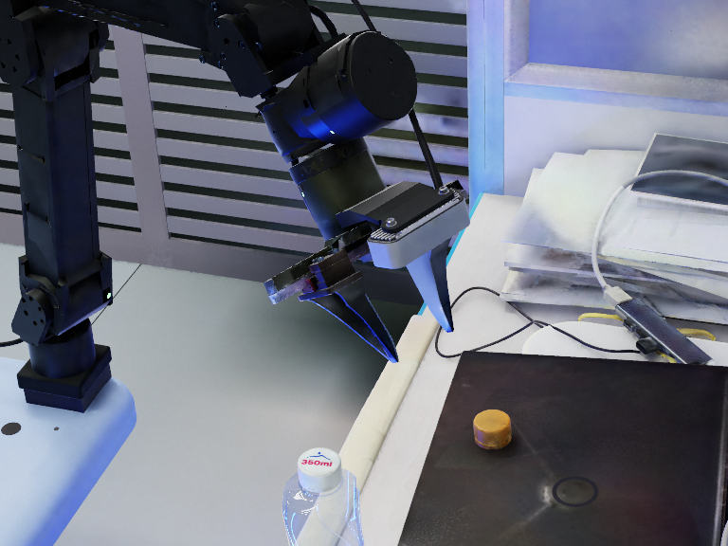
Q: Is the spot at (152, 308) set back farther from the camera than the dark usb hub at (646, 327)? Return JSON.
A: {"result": true}
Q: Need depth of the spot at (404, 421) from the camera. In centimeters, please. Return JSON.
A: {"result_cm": 138}
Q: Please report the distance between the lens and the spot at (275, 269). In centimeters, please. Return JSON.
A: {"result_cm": 291}
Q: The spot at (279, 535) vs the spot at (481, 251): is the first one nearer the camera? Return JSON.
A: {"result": false}
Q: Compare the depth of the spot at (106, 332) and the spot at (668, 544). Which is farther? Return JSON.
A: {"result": "spot at (106, 332)"}
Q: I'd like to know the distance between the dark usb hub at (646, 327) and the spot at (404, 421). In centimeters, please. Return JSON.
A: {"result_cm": 24}
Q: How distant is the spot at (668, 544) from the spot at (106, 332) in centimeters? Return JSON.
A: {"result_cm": 188}
